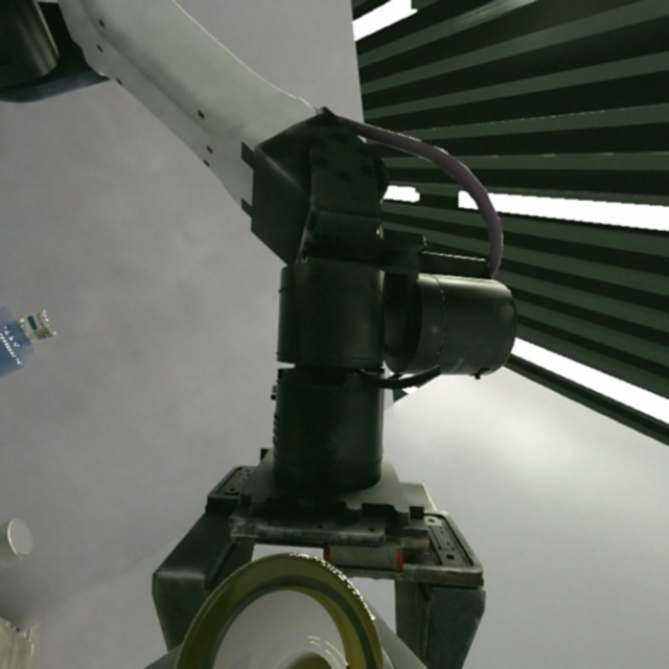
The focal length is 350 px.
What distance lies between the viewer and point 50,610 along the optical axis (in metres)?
0.657

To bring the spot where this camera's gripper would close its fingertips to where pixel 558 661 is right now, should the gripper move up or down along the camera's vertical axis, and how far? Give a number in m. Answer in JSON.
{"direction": "down", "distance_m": 0.407}

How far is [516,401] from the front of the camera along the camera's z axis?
0.938 metres

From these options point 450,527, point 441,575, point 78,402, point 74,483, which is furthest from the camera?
point 74,483

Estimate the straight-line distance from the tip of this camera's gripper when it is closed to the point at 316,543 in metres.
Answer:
0.059

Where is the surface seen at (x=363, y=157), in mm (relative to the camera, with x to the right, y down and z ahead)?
(15, -94, 184)

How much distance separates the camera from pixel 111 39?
0.209 meters

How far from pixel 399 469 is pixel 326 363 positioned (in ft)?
2.430

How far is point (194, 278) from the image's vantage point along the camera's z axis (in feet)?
1.936

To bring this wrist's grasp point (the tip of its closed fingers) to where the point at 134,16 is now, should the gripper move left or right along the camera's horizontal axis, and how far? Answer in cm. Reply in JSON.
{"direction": "left", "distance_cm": 11.0}

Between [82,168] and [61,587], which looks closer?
[82,168]

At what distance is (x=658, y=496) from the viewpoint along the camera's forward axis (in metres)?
0.675

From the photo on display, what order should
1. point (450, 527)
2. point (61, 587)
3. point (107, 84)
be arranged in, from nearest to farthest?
point (450, 527) → point (107, 84) → point (61, 587)

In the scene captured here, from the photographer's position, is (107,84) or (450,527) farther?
(107,84)

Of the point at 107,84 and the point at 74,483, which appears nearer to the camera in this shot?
the point at 107,84

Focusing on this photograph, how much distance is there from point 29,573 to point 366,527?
803 millimetres

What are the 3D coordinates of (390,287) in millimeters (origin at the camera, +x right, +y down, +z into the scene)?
(30, -25, 186)

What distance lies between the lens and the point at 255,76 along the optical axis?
8.25 inches

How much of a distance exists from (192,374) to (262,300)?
0.622ft

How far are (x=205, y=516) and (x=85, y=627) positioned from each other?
741 mm

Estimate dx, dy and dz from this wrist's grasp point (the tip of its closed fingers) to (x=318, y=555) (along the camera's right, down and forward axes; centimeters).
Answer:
(-2.4, 36.7, 59.5)

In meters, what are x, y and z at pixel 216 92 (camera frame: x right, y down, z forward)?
(-0.066, -0.136, 0.195)

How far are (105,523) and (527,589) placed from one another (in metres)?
0.761

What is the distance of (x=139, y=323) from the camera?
56.8 cm

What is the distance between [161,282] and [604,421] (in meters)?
1.019

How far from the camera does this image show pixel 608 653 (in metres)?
0.500

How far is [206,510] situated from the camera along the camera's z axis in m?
0.183
